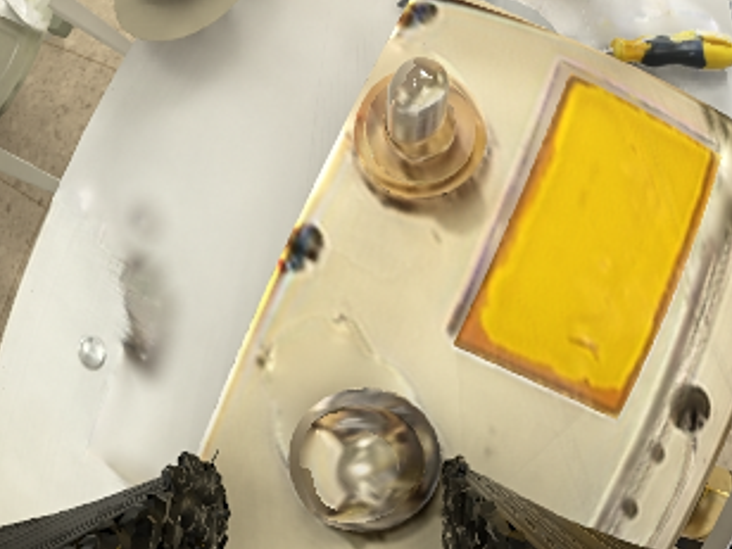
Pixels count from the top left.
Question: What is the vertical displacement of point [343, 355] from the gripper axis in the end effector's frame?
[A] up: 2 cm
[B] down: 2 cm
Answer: [A]

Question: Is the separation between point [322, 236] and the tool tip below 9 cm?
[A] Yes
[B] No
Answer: [A]

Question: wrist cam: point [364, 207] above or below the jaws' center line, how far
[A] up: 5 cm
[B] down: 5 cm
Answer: [A]

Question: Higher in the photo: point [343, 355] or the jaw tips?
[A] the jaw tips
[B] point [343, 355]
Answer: [B]

